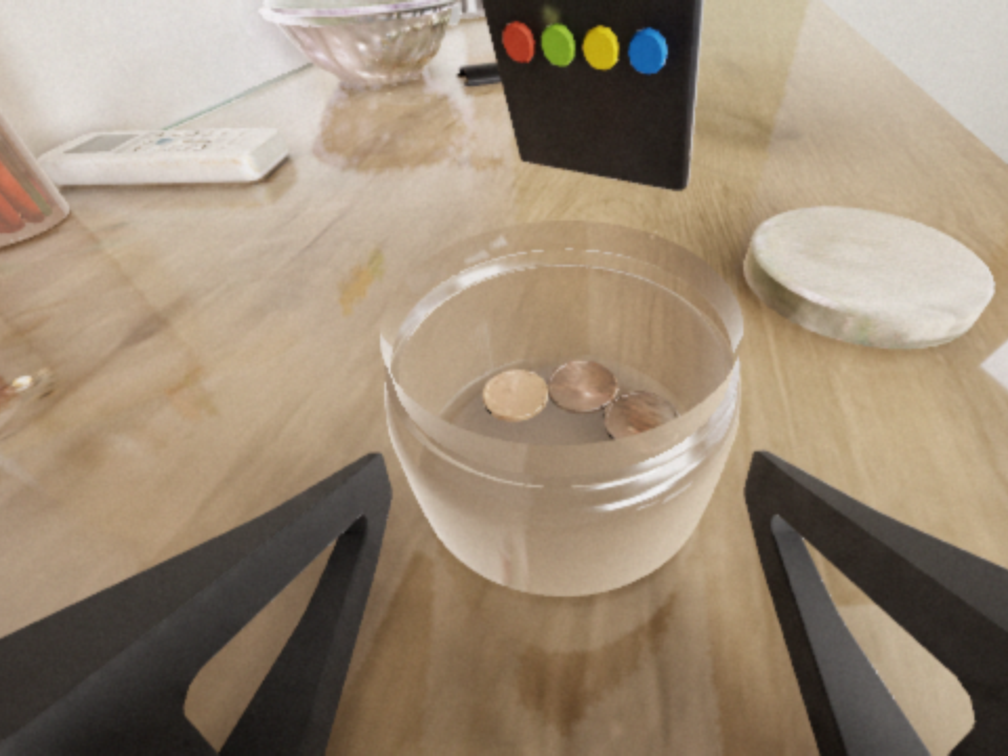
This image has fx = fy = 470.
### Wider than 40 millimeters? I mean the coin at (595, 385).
No

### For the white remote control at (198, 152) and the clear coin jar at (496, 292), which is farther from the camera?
white remote control

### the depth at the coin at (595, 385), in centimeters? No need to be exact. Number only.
16

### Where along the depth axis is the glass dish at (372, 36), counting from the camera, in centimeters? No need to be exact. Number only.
41

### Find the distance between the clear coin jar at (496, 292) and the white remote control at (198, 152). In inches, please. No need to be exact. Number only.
11

